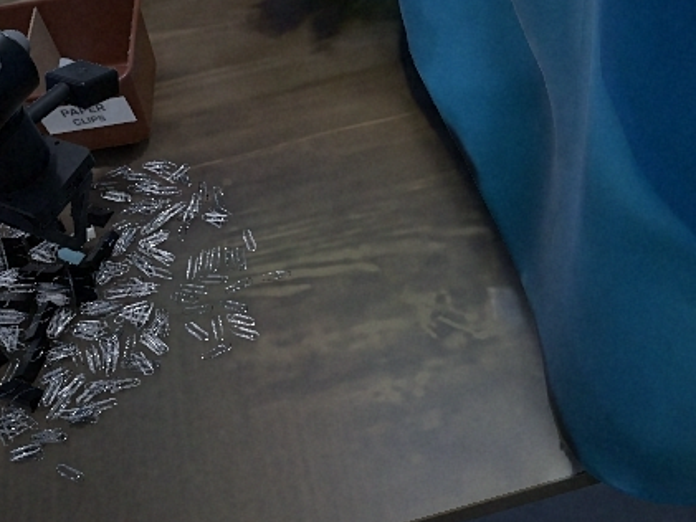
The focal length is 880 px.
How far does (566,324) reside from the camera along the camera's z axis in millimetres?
517

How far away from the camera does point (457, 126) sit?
0.76 metres

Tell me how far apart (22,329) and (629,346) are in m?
0.49

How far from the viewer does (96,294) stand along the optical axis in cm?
72.6

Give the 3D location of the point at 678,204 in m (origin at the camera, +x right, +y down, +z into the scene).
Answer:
(0.124, -0.022, 0.327)

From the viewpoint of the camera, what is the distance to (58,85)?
674 millimetres

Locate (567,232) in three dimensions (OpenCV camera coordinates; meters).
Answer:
(0.124, -0.017, 0.494)

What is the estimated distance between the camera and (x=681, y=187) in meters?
0.32

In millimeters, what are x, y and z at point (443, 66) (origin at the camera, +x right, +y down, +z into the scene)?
(86, -173, 770)

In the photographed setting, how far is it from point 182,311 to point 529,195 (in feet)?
0.94

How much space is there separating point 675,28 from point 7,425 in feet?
1.87

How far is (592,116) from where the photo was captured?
353mm

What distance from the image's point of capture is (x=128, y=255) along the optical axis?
28.99 inches

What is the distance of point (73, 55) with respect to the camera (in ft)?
2.85

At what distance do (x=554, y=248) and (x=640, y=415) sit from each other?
11.8 cm

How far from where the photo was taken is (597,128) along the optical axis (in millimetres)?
340
